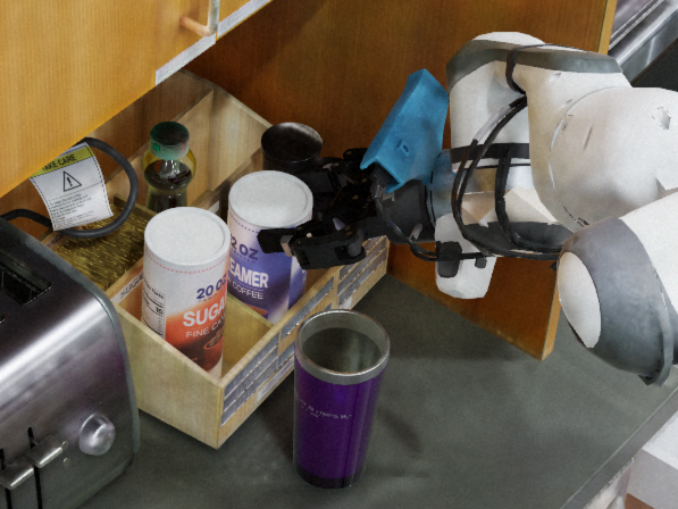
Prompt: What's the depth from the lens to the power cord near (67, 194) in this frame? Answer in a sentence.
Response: Its depth is about 2.32 m.

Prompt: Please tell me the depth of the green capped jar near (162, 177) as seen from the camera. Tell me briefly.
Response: Around 2.41 m.

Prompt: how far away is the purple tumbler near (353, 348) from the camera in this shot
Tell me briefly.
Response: About 2.31 m.

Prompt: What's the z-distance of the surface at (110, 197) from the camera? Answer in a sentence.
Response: The depth is 2.44 m.

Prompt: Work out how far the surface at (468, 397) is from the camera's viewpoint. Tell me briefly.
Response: Roughly 2.45 m.

